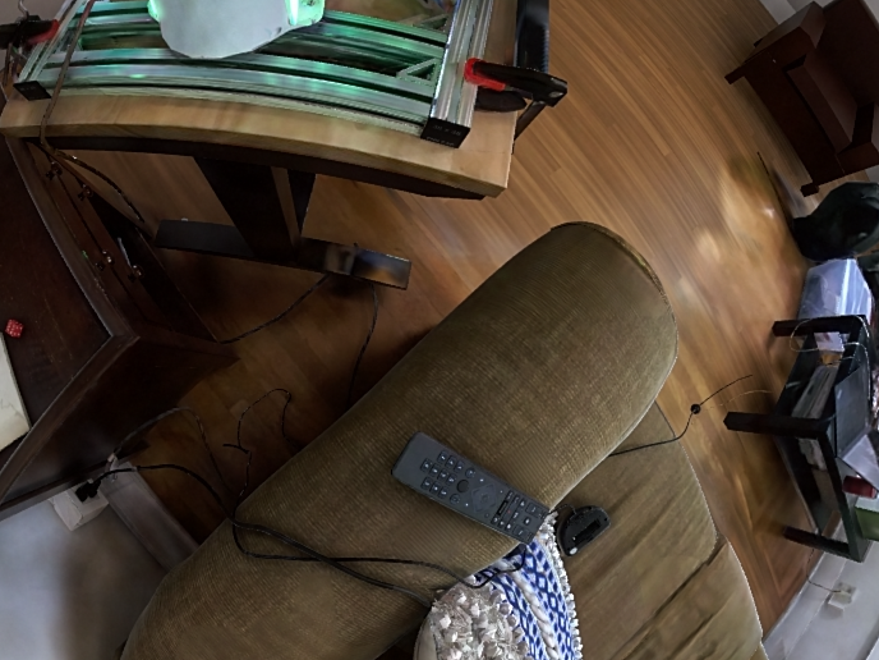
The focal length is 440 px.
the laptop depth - 84 centimeters
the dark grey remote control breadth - 5 centimeters
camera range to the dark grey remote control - 37 centimeters
